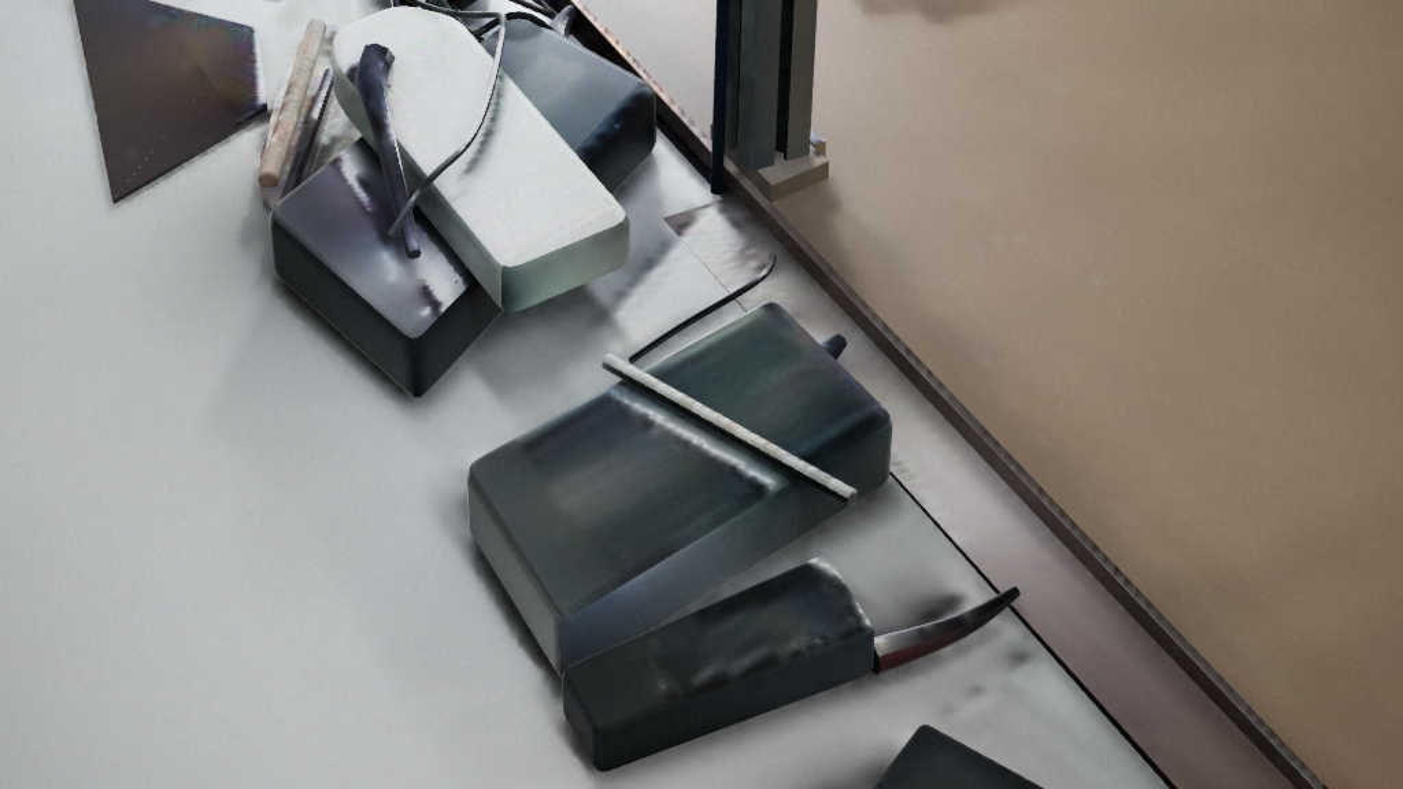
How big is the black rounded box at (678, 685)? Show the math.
Actual size ~ 15.0 cm
Opposite edges: (574, 730), (860, 608)
Apparent size = sqrt((860 - 574)**2 + (730 - 608)**2) = 311 px
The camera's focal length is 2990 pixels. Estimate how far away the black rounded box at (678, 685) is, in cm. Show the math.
Distance from the camera = focal length * actual size / apparent size = 2990 * 15.0 / 311 = 144.2 cm
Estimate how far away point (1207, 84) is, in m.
1.780
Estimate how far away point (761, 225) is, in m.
1.698
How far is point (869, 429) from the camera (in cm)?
149.2
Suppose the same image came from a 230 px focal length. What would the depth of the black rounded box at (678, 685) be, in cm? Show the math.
Distance from the camera = focal length * actual size / apparent size = 230 * 15.0 / 311 = 11.1 cm
